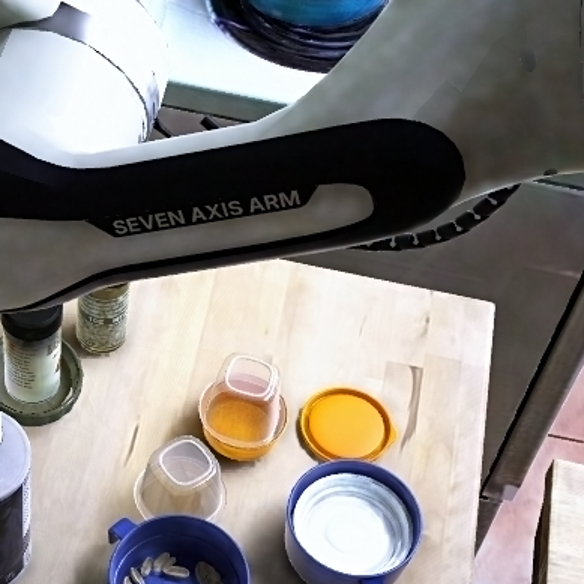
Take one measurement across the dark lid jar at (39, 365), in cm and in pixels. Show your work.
Real span ≈ 4.5 cm
Edge pixels: (4, 365), (59, 365)
Span in pixels = 59 - 4 = 55 px
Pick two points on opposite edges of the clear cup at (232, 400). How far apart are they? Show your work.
Real span ≈ 7.1 cm
Edge pixels: (200, 400), (283, 400)
Span in pixels = 283 - 200 = 83 px
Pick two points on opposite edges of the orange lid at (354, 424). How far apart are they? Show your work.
Real span ≈ 7.9 cm
Edge pixels: (300, 424), (391, 424)
Span in pixels = 391 - 300 = 91 px
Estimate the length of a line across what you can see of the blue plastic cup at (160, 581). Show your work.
Real span ≈ 10.7 cm
Edge pixels: (108, 581), (248, 581)
Span in pixels = 248 - 108 = 140 px
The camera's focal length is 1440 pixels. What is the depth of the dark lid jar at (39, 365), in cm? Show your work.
Distance from the camera = focal length × real span / span in pixels = 1440 × 4.5 / 55 = 117.8 cm
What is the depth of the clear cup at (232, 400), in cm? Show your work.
Distance from the camera = focal length × real span / span in pixels = 1440 × 7.1 / 83 = 123.2 cm
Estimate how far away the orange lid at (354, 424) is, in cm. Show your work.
Distance from the camera = focal length × real span / span in pixels = 1440 × 7.9 / 91 = 125.0 cm
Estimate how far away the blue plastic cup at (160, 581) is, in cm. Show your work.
Distance from the camera = focal length × real span / span in pixels = 1440 × 10.7 / 140 = 110.1 cm
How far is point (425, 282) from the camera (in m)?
1.646
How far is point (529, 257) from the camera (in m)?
1.577
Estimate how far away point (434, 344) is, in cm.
130.2
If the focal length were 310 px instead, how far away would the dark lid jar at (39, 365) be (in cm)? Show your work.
Distance from the camera = focal length × real span / span in pixels = 310 × 4.5 / 55 = 25.4 cm
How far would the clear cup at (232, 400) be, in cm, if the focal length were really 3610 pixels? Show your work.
Distance from the camera = focal length × real span / span in pixels = 3610 × 7.1 / 83 = 308.8 cm
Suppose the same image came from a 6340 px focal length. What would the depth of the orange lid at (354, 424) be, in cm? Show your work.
Distance from the camera = focal length × real span / span in pixels = 6340 × 7.9 / 91 = 550.4 cm
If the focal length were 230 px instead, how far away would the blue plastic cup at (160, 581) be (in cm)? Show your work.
Distance from the camera = focal length × real span / span in pixels = 230 × 10.7 / 140 = 17.6 cm
